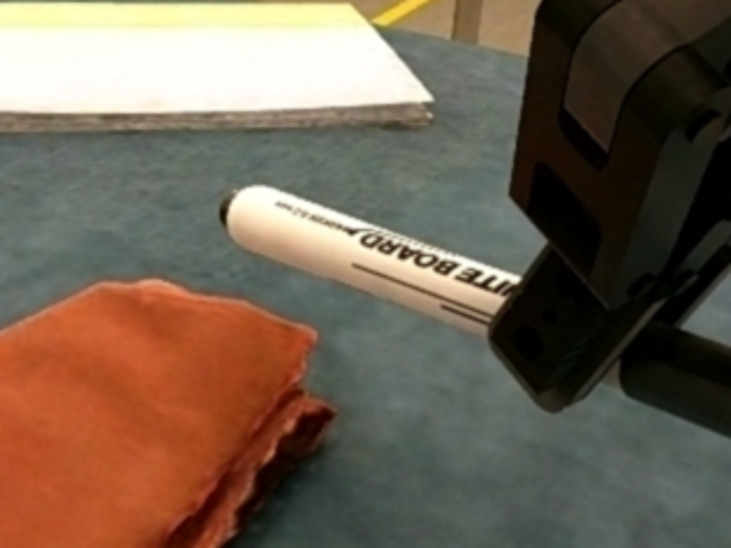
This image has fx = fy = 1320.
<question>Which object has the greater depth, the spot at (x=114, y=475) or the spot at (x=70, y=107)?</question>
<answer>The spot at (x=70, y=107)</answer>
<question>Tell me the distance from the viewpoint to the black marker at (x=355, y=246).</question>
<answer>289 mm</answer>
<question>how far is it the black marker at (x=355, y=246) to the spot at (x=283, y=56)</question>
<answer>285 mm</answer>
<question>Need to know if the spot at (x=699, y=77) is further from the camera than the spot at (x=408, y=169). (Y/N)</question>
<answer>N</answer>
<question>Depth estimate for the spot at (x=283, y=56), please.</question>
<answer>558 mm</answer>
<question>please estimate depth for the spot at (x=33, y=347)</question>
<answer>316 mm</answer>
<question>Give the depth of the spot at (x=72, y=119) relative to the camera.</question>
<answer>492 mm</answer>
